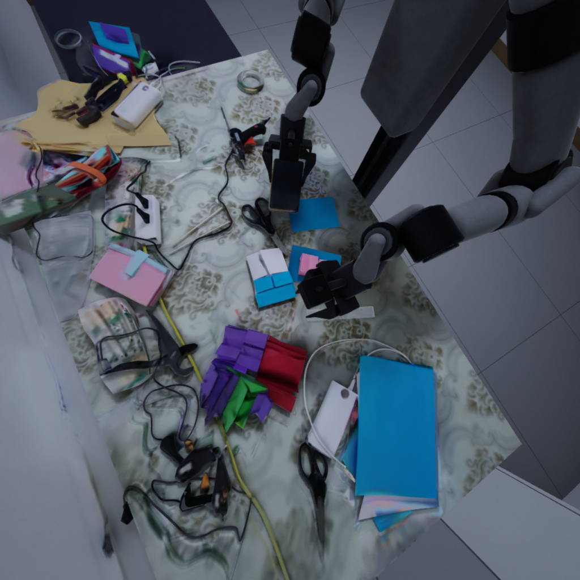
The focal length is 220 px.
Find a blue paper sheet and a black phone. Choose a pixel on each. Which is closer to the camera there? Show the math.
Blue paper sheet: pixel (323, 217), depth ≈ 66.1 cm
Black phone: pixel (290, 197), depth ≈ 57.1 cm
Compare the depths: 57.1 < 66.1
Closer to the camera: black phone
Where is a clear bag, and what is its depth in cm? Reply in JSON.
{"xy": [64, 271], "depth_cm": 54.2}
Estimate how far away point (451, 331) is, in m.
1.423
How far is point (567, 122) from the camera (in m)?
0.303
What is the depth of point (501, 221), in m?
0.328
